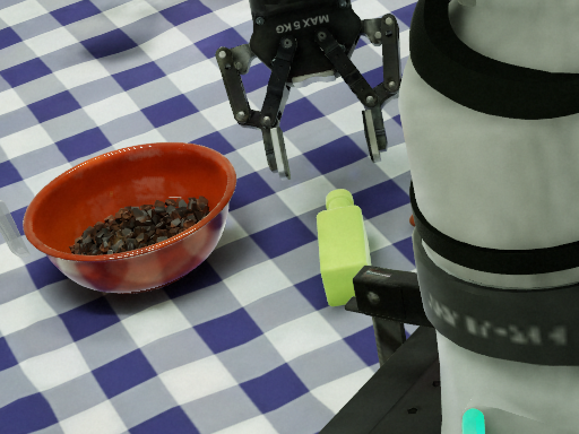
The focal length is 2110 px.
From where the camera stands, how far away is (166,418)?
1.426 metres

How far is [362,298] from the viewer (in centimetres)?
118.8

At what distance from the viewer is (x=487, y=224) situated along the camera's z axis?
2.830 feet

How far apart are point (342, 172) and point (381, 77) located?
0.152 m

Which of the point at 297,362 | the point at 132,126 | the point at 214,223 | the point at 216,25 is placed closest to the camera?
the point at 297,362

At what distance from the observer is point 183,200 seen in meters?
1.630

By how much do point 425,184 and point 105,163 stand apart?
2.587 ft

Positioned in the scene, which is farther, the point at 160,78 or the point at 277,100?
the point at 160,78

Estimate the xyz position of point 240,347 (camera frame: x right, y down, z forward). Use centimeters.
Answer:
(-3.5, 9.2, 148.0)

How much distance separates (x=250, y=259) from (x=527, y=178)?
2.442ft

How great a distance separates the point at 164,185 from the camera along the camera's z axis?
64.77 inches

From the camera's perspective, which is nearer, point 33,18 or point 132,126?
point 132,126

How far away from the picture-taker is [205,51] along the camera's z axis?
1.893m

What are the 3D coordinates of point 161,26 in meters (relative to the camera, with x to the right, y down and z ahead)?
(-0.119, -0.177, 1.957)

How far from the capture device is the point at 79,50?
1949mm

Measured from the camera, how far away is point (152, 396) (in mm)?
1452

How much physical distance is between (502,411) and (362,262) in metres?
0.585
